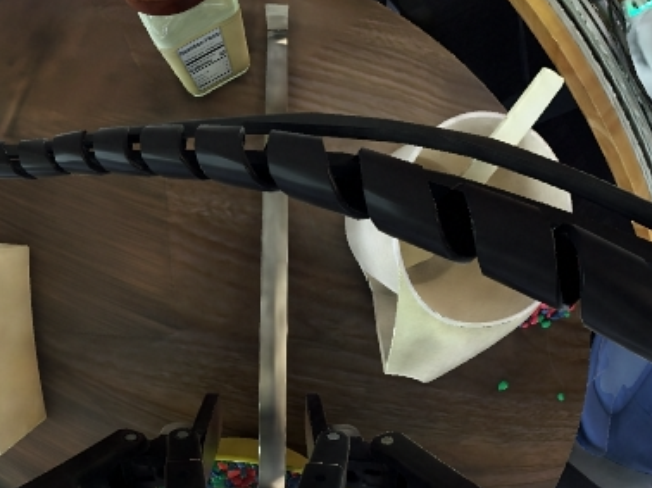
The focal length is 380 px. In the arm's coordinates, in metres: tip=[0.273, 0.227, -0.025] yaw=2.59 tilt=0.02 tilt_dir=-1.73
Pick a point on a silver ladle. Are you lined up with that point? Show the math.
Silver ladle: at (276, 271)
Going straight down, the gripper lands at: (267, 364)
Error right in the picture ≈ 0.007 m
Error up in the picture ≈ 0.065 m
Picture right, in the arm's axes = (cos(yaw), sin(yaw)) = (cos(2.59), sin(2.59)) = (-0.852, 0.524)
Picture up, in the arm's axes = (-sin(yaw), cos(yaw)) = (-0.524, -0.852)
Move = error right × picture right + error up × picture up = 0.007 × (-0.852, 0.524) + 0.065 × (-0.524, -0.852) = (-0.040, -0.052) m
Target = tip + move = (0.273, 0.227) + (-0.040, -0.052) = (0.233, 0.175) m
Distance to move = √((-0.040)² + (-0.052)²) = 0.066 m
Lined up (within 0.02 m)? 0.066 ≥ 0.02, so no
